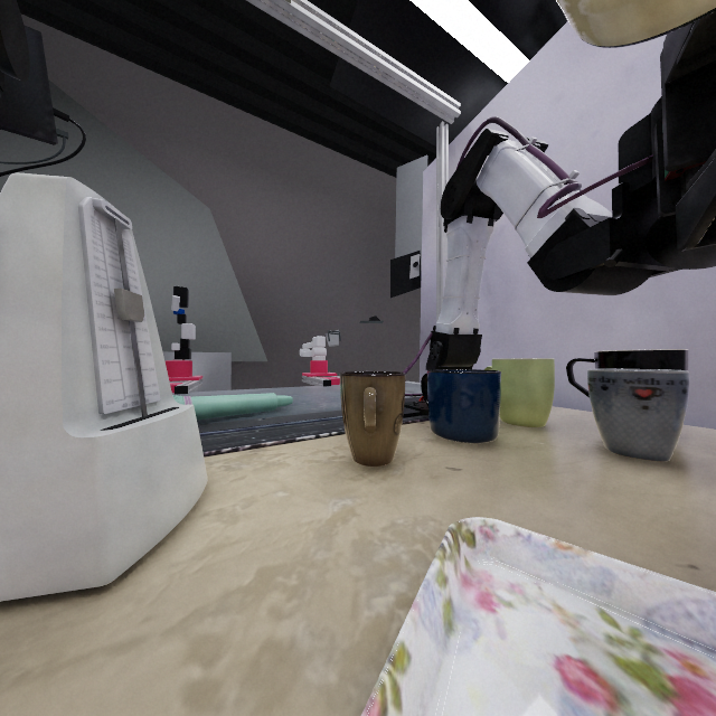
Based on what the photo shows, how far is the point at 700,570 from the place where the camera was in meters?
0.111

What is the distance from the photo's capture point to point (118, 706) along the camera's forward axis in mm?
68

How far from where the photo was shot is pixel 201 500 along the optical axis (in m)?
0.168

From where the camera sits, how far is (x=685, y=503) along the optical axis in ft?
0.531

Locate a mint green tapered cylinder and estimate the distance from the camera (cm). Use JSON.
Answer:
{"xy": [214, 405], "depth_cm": 35.1}

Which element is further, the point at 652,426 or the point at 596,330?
the point at 596,330

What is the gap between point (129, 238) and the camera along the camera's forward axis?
0.514 ft

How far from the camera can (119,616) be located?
0.091 meters

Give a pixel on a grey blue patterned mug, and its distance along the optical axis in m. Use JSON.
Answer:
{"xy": [652, 407], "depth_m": 0.221}

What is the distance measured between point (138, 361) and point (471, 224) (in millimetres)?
461

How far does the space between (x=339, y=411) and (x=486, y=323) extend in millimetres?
564

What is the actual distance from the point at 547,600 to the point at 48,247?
27.4cm

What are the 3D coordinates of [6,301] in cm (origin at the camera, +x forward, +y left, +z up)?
(10.8, 16.2, 2.6)

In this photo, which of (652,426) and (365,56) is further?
(365,56)

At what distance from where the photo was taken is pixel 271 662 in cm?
7.7

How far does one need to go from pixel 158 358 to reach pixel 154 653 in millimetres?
158

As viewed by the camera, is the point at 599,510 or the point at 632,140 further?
the point at 632,140

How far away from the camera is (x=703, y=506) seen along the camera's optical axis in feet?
0.523

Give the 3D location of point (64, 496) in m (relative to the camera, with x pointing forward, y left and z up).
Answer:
(0.101, 0.128, -0.060)
